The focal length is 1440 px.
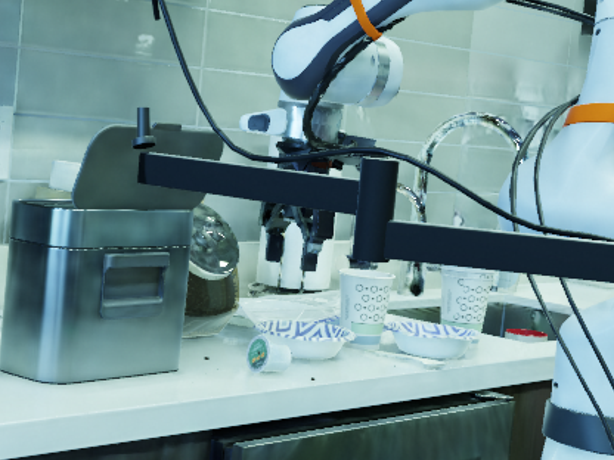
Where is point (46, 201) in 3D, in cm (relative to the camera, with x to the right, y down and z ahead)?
(-33.2, -3.7, 182.3)

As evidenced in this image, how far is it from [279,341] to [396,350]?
0.813 feet

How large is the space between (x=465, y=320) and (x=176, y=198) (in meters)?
0.661

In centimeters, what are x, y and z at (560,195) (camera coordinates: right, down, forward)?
(24.9, -3.4, 143.1)

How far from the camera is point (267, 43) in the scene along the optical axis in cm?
264.4

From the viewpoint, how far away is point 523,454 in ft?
7.644

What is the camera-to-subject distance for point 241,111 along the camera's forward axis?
261.3 centimetres

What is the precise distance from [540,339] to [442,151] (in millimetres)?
459

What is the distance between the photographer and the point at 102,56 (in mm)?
2348

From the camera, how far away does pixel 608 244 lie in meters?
1.036

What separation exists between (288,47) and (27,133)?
652 mm

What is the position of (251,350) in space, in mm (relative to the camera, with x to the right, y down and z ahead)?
(-75, 163, 1947)

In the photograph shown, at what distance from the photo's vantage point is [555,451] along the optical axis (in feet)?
4.749

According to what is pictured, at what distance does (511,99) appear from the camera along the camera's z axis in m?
3.276

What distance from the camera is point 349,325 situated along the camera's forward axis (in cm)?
220.5

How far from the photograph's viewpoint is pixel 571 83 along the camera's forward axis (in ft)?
11.364
